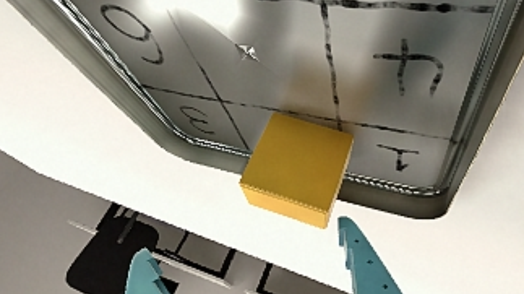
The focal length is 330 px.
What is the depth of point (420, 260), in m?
0.287
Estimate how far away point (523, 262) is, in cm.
21.4
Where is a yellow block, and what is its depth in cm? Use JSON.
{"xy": [291, 181], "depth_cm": 13.8}
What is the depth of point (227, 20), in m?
0.114
